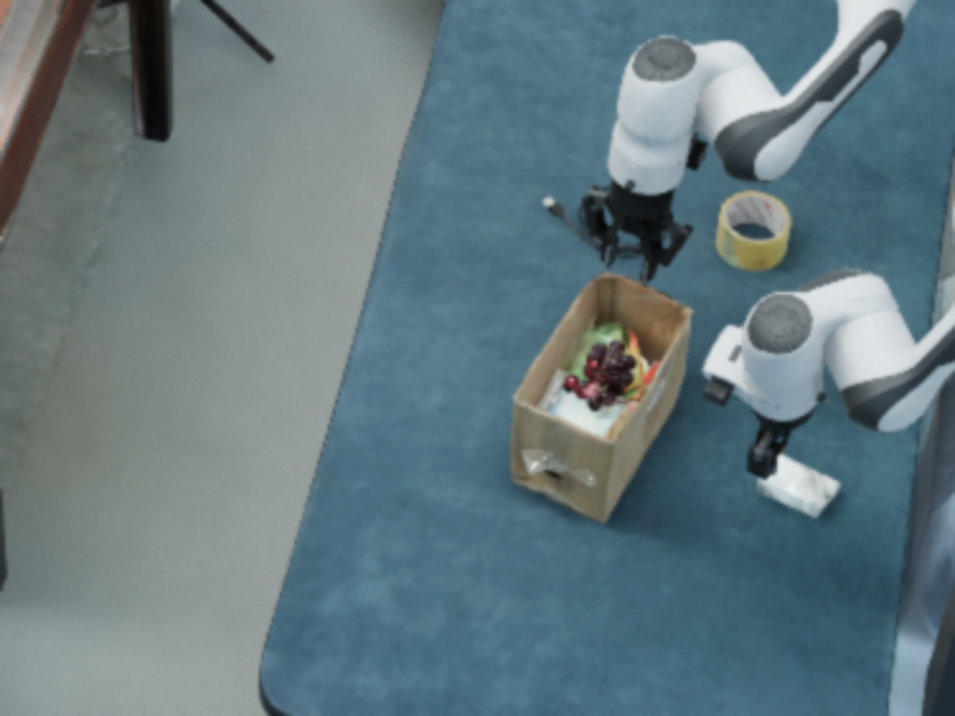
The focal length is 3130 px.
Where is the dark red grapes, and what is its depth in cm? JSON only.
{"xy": [618, 371], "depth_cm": 371.5}
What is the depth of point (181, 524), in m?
4.58
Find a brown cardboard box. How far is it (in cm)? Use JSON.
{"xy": [671, 331], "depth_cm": 379.5}
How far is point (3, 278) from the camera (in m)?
4.85
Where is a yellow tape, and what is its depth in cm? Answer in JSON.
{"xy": [778, 217], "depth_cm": 403.2}
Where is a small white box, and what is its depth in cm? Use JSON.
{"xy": [811, 498], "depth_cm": 375.3}
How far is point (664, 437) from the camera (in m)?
3.82
